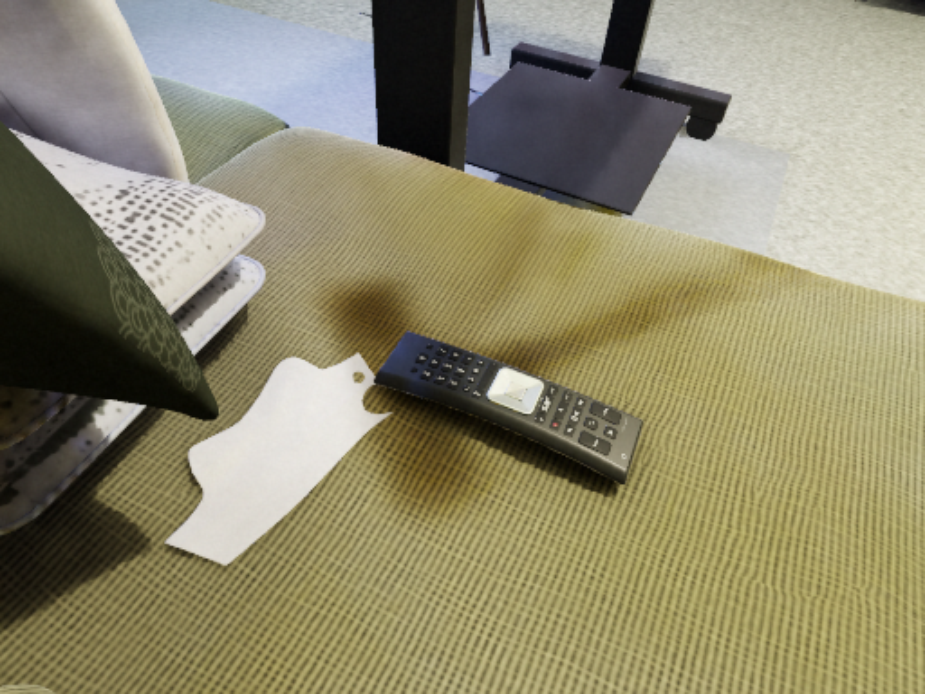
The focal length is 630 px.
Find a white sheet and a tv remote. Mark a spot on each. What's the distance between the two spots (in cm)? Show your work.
White sheet: at (270, 454), depth ~ 44.2 cm
Tv remote: at (548, 414), depth ~ 44.7 cm
Gap in the image plane ~ 19.8 cm
Depth gap = 44.7 - 44.2 = 0.5 cm
Total distance = sqrt(gap in the image plane**2 + depth gap**2) = sqrt(19.8**2 + 0.5**2) = 19.8 cm
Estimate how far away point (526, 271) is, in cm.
58.1
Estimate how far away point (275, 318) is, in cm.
52.9
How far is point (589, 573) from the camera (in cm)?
40.1
